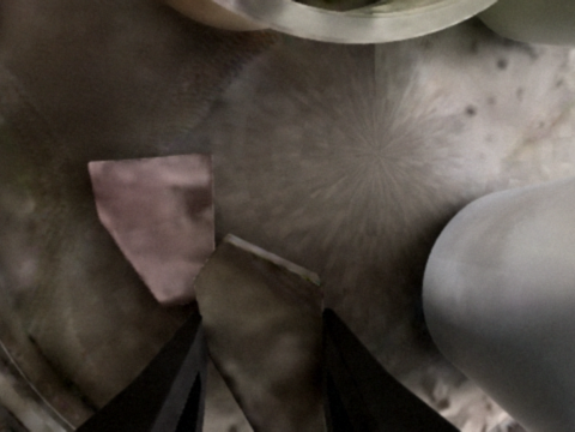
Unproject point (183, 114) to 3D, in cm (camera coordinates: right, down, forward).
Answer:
(-3.2, -3.1, 12.7)

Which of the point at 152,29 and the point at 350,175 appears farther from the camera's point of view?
the point at 350,175

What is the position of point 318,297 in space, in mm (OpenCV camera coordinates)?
(7, 20, 104)

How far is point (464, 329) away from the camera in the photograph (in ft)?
0.44

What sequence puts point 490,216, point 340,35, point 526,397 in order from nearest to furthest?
point 340,35, point 526,397, point 490,216

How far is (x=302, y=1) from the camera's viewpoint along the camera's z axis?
8.1 cm

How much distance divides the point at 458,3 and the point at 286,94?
0.07 meters

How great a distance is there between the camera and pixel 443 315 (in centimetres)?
14.6

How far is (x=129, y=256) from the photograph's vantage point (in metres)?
0.12

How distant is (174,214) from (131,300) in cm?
3.0

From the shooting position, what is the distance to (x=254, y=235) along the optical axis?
13.8 cm

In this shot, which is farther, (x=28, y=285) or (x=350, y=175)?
(x=350, y=175)

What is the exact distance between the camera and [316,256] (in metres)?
0.15

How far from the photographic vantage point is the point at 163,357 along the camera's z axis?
0.08 m

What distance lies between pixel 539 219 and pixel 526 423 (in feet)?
0.18

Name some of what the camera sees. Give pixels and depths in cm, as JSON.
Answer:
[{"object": "angular chip", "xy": [240, 294], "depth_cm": 10.2}, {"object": "pink shard", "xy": [161, 241], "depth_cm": 12.6}]

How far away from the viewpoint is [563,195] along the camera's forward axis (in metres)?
0.12

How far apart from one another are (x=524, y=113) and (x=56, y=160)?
16.9cm
